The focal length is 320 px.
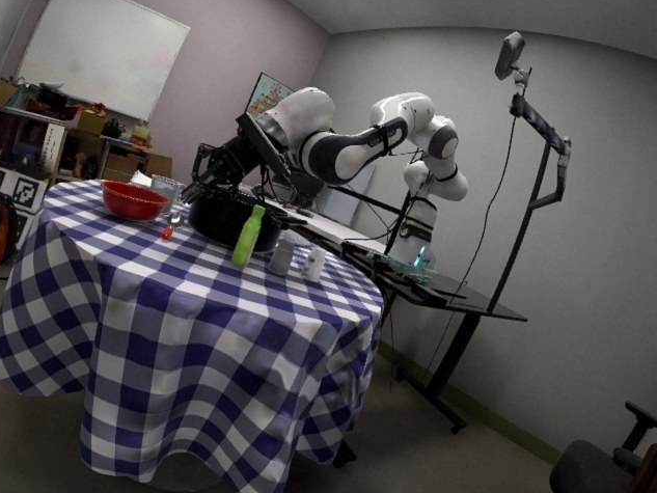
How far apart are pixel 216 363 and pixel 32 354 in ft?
1.261

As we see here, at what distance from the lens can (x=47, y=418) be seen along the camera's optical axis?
632 millimetres

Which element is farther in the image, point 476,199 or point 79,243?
point 476,199

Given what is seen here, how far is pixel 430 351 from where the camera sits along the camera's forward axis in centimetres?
203.0

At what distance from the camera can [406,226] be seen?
3.764ft

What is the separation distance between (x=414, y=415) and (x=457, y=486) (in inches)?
21.17

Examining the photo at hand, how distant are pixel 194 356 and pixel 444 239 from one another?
6.395 ft

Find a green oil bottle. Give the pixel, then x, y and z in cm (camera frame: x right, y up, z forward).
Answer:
(243, 255), at (-16.1, -1.8, 59.4)

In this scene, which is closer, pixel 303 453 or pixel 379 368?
pixel 303 453

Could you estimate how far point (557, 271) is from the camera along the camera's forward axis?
157.0 centimetres

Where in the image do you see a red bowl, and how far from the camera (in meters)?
(124,203), 0.529 meters

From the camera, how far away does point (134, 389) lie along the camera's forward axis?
35.9cm

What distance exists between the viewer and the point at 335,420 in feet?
2.002

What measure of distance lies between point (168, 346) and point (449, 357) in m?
1.635

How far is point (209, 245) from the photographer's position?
0.649 m

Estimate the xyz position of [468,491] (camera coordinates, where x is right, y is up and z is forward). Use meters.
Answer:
(0.635, -1.087, 1.045)

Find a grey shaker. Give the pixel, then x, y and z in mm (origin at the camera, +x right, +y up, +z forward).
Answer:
(277, 258), at (-102, -25, 640)

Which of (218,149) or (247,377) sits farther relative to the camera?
(218,149)

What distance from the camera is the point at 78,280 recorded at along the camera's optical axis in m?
0.406

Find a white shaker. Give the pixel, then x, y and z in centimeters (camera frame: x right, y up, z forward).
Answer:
(317, 255), at (-2.4, -2.0, 68.9)

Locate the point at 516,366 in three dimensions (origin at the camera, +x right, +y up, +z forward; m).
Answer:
(1.154, -0.734, 1.642)
